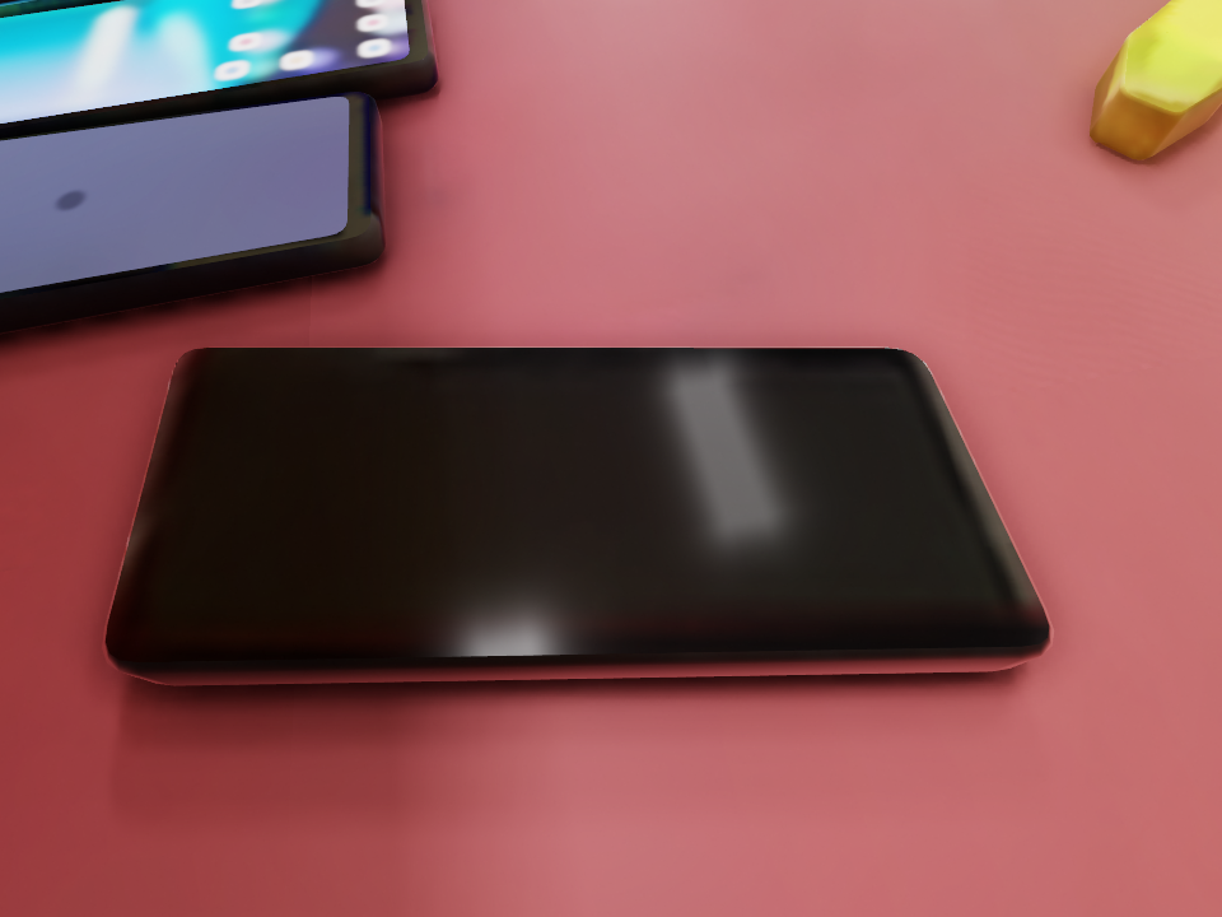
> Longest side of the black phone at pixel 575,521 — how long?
16.0 cm
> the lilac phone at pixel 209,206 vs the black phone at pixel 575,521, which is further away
the lilac phone
